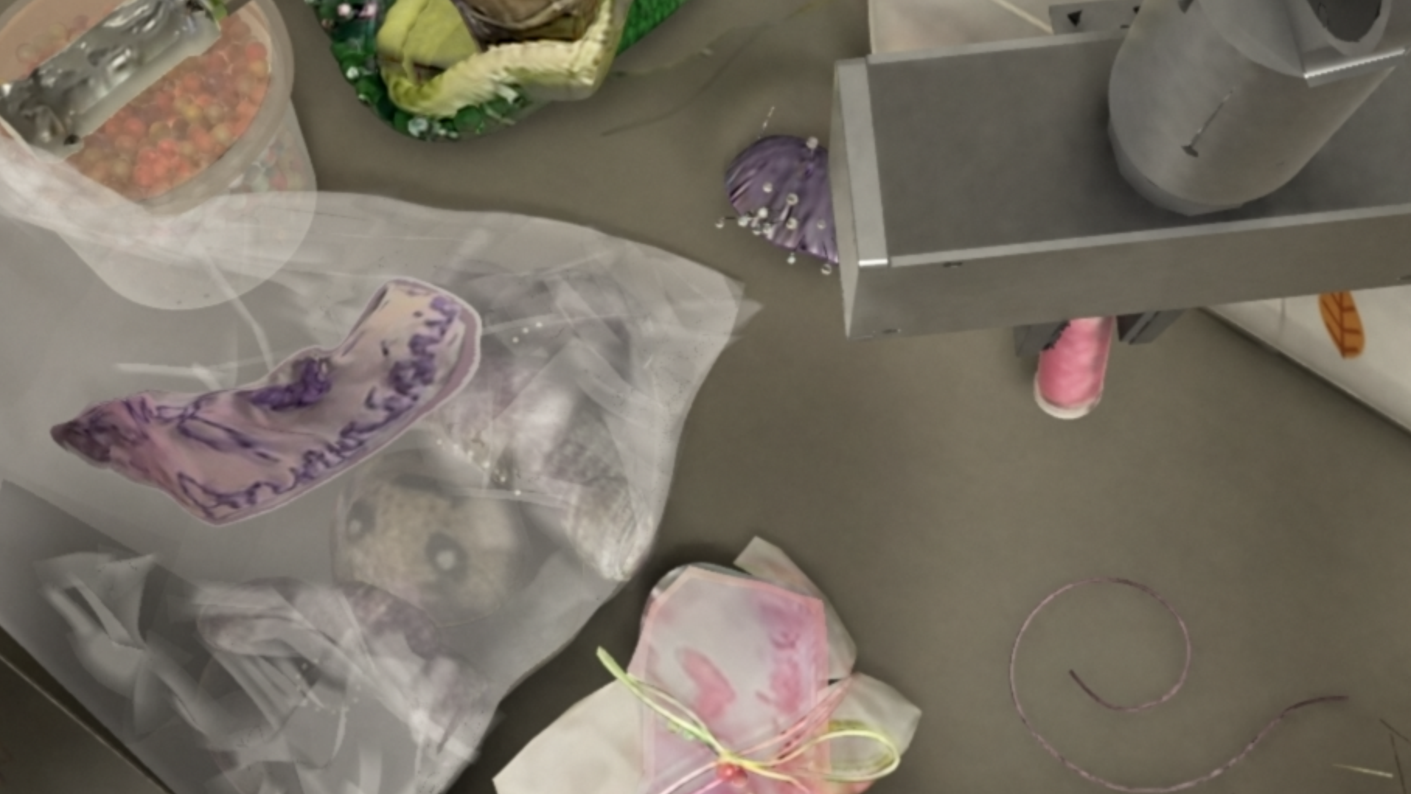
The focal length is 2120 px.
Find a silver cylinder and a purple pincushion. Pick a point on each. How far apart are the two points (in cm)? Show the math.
Silver cylinder: pixel (100, 89), depth ~ 66.3 cm
Purple pincushion: pixel (788, 208), depth ~ 69.6 cm
Difference across the image ~ 21.8 cm
Depth difference = 69.6 - 66.3 = 3.3 cm
Total distance = sqrt(difference across the image**2 + depth difference**2) = sqrt(21.8**2 + 3.3**2) = 22.0 cm
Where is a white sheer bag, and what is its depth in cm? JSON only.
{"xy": [240, 572], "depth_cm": 62.0}
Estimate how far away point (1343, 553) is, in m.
0.646
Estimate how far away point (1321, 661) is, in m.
0.632
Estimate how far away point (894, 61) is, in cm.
42.8
